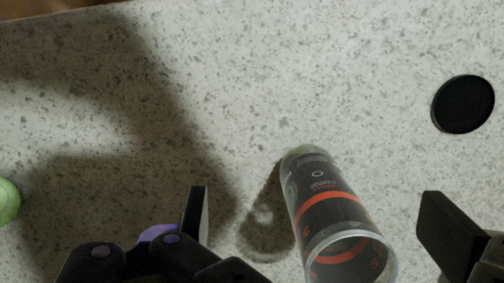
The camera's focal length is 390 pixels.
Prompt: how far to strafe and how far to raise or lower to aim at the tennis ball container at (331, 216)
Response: Just 4.6cm right and 8.9cm down.

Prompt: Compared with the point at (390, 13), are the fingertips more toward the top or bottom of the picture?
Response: The fingertips are nearer the bottom of the picture than the point at (390, 13).

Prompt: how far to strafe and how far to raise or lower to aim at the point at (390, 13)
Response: Just 14.4cm right and 7.3cm up.

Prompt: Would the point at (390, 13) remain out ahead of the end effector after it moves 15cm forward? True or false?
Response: True

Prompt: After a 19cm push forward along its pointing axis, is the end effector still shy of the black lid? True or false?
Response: True

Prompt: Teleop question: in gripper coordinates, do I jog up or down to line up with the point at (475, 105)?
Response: Shift down.

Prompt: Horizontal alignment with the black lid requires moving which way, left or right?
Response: That's right.

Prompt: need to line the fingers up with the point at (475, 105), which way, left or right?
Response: Right, no doubt.

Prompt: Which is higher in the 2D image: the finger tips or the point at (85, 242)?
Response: The finger tips are higher in the 2D image.

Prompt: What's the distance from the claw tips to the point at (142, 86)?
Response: Around 34.6cm to the point at (142, 86).

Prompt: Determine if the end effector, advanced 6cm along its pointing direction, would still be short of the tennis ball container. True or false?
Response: True

